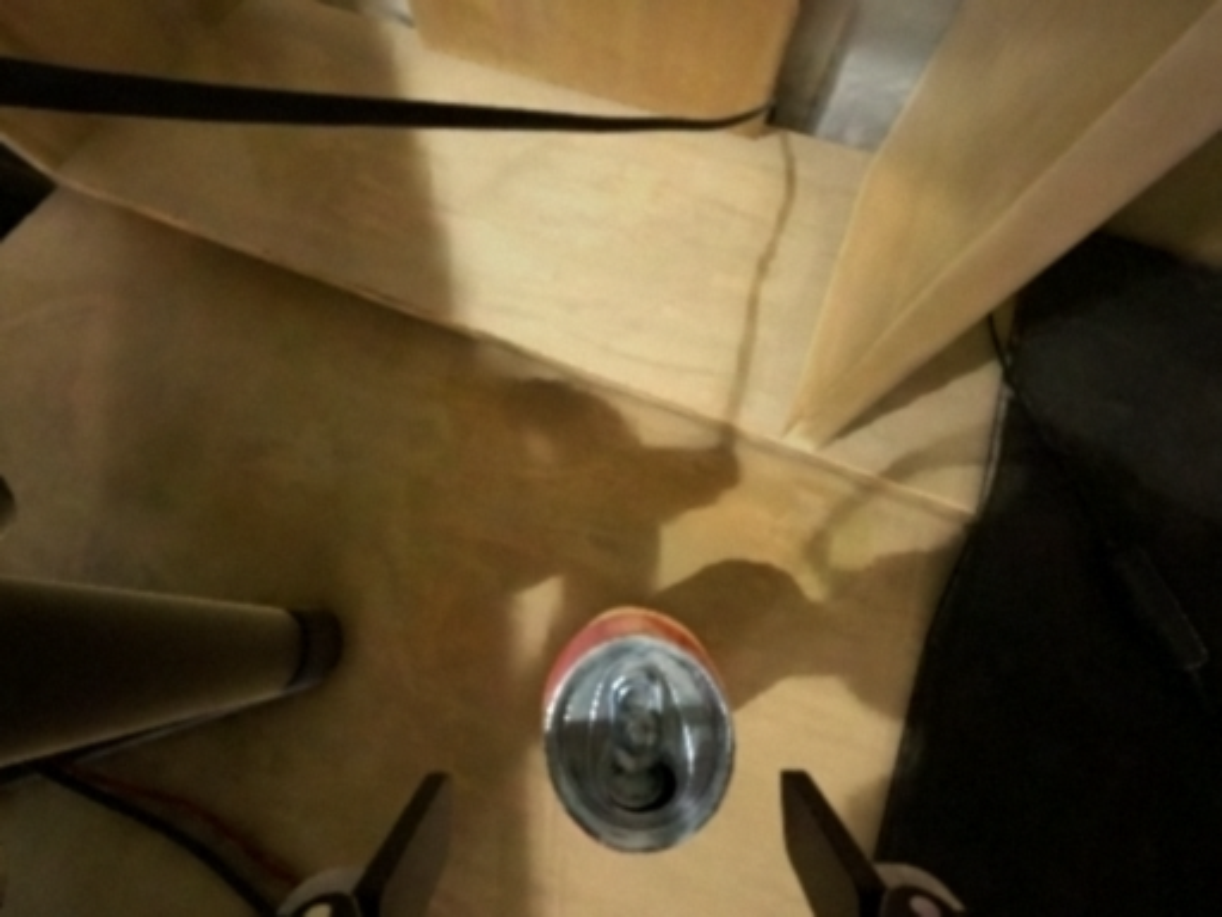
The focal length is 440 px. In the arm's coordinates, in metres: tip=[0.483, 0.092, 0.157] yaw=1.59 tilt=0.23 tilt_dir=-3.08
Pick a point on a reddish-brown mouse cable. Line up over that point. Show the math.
Reddish-brown mouse cable: at (146, 794)
Going straight down, the gripper lands at: (616, 700)
Gap right in the image ≈ -0.224 m
Gap up in the image ≈ -0.039 m
Image right, in the arm's axes = (cos(yaw), sin(yaw)) = (cos(1.59), sin(1.59)) = (-0.019, 1.000)
Image up, in the arm's axes = (-sin(yaw), cos(yaw)) = (-1.000, -0.019)
Move = gap right * image right + gap up * image up = -0.224 * (-0.019, 1.000) + (-0.039) * (-1.000, -0.019) = (0.043, -0.223) m
Goal = tip + move = (0.483, 0.092) + (0.043, -0.223) = (0.526, -0.131) m
Length of the move = sqrt(0.043^2 + (-0.223)^2) = 0.227 m
Lined up already (within 0.02 m)? 0.227 >= 0.02, so no
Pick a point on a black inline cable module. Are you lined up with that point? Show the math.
Black inline cable module: at (1115, 557)
Going straight down, the gripper lands at: (616, 700)
Gap right in the image ≈ 0.253 m
Gap up in the image ≈ 0.070 m
Image right, in the arm's axes = (cos(yaw), sin(yaw)) = (cos(1.59), sin(1.59)) = (-0.019, 1.000)
Image up, in the arm's axes = (-sin(yaw), cos(yaw)) = (-1.000, -0.019)
Move = gap right * image right + gap up * image up = 0.253 * (-0.019, 1.000) + 0.070 * (-1.000, -0.019) = (-0.075, 0.252) m
Goal = tip + move = (0.483, 0.092) + (-0.075, 0.252) = (0.408, 0.344) m
Length of the move = sqrt((-0.075)^2 + 0.252^2) = 0.263 m
Lined up (within 0.02 m)? 0.263 >= 0.02, so no
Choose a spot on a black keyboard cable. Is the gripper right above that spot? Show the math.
Black keyboard cable: at (84, 791)
Going straight down, the gripper lands at: (616, 700)
Gap right in the image ≈ -0.248 m
Gap up in the image ≈ -0.036 m
Image right, in the arm's axes = (cos(yaw), sin(yaw)) = (cos(1.59), sin(1.59)) = (-0.019, 1.000)
Image up, in the arm's axes = (-sin(yaw), cos(yaw)) = (-1.000, -0.019)
Move = gap right * image right + gap up * image up = -0.248 * (-0.019, 1.000) + (-0.036) * (-1.000, -0.019) = (0.041, -0.247) m
Goal = tip + move = (0.483, 0.092) + (0.041, -0.247) = (0.524, -0.155) m
Length of the move = sqrt(0.041^2 + (-0.247)^2) = 0.250 m
Lined up (within 0.02 m)? 0.250 >= 0.02, so no
